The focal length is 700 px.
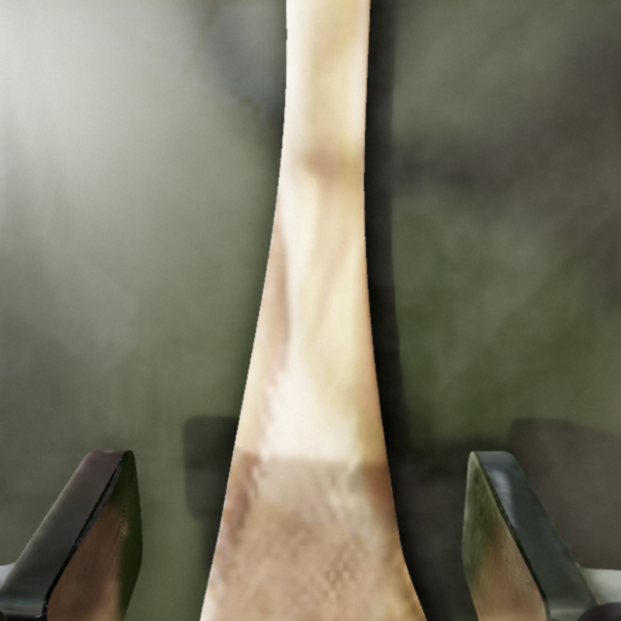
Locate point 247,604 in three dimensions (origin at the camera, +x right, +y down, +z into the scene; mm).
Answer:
(-12, 54, 129)

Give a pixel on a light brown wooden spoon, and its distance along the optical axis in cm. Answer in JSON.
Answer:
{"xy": [302, 447], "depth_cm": 12.0}

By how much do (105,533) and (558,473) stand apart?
0.083 m

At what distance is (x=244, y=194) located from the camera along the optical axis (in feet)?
0.391

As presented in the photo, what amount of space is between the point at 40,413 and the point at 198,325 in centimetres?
3.5

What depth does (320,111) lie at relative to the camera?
4.19 inches

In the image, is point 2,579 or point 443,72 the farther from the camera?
point 443,72

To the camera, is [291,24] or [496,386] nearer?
[291,24]

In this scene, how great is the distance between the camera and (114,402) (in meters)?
0.129

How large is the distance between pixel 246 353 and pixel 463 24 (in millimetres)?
66

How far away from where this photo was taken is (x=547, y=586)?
7.9 cm

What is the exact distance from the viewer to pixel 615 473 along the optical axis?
0.433 feet

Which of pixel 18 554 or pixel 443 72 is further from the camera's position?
pixel 18 554

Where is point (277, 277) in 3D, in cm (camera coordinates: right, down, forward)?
(-0.5, -0.5, 11.2)

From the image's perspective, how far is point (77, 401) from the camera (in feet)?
0.424

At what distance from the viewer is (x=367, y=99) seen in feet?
0.378

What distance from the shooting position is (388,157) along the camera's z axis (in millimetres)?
117

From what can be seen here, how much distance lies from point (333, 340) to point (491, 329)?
1.18 inches
